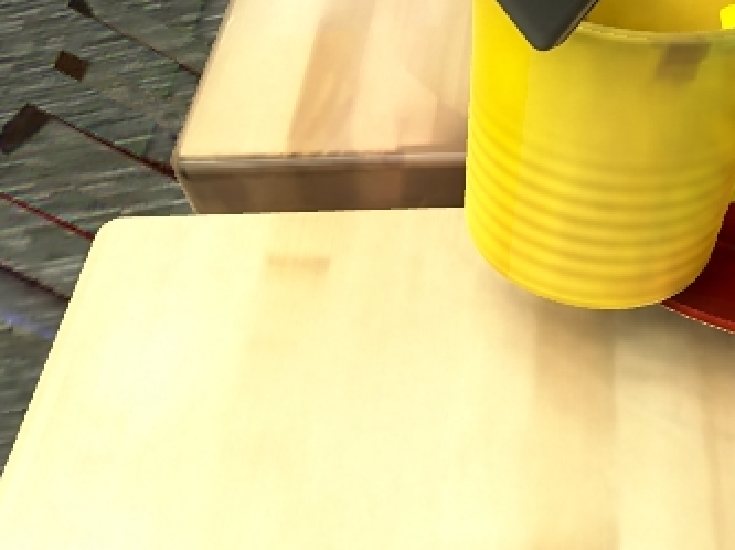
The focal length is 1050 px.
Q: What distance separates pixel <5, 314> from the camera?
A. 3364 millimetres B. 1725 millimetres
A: B.
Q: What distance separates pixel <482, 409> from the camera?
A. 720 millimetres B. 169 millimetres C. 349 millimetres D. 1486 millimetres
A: C.
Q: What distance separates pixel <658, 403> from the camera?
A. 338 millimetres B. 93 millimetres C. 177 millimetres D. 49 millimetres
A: A.
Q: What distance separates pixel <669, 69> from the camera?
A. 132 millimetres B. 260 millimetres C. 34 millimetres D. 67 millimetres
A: B.
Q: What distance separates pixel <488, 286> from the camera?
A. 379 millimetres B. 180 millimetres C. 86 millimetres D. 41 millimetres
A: A.
